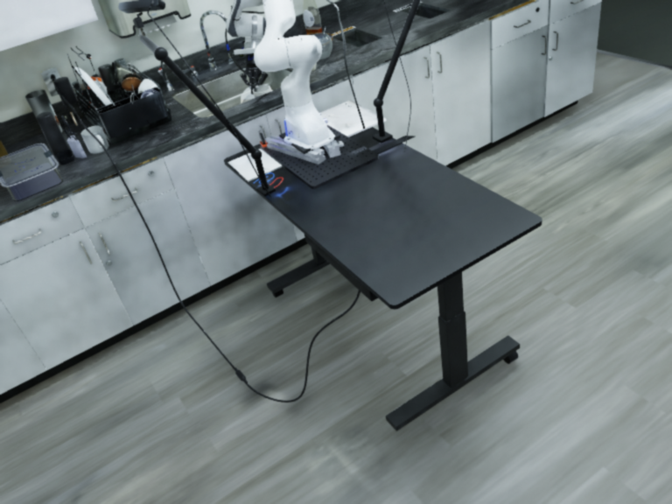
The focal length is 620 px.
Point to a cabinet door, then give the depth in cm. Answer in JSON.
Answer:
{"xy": [66, 322], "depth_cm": 264.0}

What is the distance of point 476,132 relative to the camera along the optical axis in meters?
3.512

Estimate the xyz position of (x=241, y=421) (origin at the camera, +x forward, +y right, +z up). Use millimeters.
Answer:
(2440, -373, -665)

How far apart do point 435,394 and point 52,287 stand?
62.48 inches

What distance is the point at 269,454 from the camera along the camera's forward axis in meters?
2.298

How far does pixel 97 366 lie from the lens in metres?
2.814

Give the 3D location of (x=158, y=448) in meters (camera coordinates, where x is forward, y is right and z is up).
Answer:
(2.400, -0.685, -0.759)

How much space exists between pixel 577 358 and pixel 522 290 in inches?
17.22

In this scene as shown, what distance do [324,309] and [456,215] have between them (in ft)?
3.387

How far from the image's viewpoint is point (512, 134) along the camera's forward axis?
3820mm

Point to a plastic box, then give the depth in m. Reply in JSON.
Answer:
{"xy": [37, 173], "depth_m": 2.309}

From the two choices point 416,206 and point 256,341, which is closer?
point 416,206

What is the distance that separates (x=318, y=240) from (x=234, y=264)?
3.442 ft

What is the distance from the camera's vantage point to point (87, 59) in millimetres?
2784

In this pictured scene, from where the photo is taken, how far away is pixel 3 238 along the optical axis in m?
2.341

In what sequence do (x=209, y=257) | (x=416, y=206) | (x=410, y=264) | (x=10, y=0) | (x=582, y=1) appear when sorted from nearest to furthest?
(x=410, y=264) < (x=416, y=206) < (x=10, y=0) < (x=209, y=257) < (x=582, y=1)

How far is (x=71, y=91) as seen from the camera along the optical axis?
2653 millimetres

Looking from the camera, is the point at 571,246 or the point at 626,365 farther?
the point at 571,246

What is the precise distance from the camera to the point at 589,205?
3.175 m
